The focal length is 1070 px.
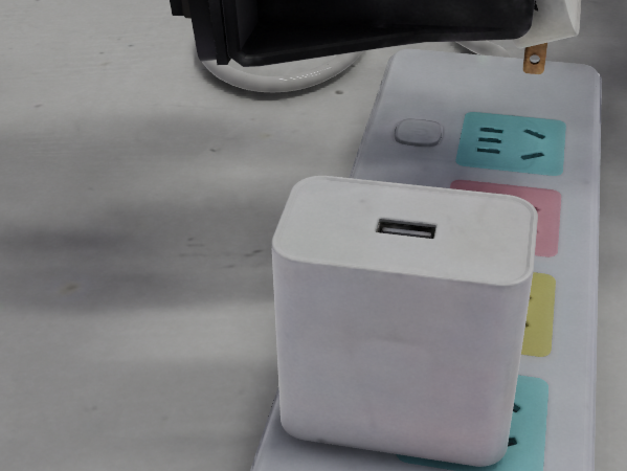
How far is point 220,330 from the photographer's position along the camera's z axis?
1.086ft

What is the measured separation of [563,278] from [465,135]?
78 millimetres

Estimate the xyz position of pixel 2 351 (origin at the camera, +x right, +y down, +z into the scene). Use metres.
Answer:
(-0.095, 0.035, 0.325)

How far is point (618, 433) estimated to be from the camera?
0.970 ft

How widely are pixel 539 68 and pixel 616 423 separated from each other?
0.346ft

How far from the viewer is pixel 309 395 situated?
243 millimetres

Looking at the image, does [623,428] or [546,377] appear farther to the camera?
[623,428]

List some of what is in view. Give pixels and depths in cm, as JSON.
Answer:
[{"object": "white power cord", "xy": [253, 80], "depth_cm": 44.0}, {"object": "white charger plug", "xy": [378, 339], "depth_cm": 22.8}]

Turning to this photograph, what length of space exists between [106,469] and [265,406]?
0.048 metres

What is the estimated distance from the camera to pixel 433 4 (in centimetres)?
28.1

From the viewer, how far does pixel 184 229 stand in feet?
1.221

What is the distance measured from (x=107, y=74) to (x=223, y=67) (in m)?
0.053

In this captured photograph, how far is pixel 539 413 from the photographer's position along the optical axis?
261 mm

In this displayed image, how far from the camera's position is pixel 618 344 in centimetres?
32.4

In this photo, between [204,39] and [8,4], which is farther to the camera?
[8,4]

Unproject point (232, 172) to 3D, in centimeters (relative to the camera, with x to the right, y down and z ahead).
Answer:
(-3.0, -2.4, 40.0)

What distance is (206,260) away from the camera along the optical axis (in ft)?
1.177

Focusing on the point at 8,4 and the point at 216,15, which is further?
the point at 8,4
